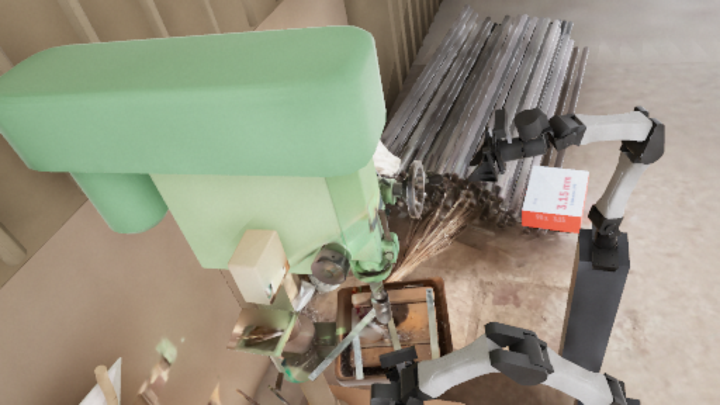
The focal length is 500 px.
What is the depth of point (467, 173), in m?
2.755
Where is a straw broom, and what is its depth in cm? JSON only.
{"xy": [433, 242], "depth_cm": 265.8}
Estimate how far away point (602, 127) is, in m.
1.210
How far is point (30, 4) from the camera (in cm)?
115.9
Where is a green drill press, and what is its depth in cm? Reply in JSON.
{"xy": [303, 131], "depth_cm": 81.8}
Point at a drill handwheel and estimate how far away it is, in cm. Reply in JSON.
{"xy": [409, 183], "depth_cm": 111.6}
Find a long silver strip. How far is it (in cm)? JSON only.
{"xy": [362, 325], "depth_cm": 149.3}
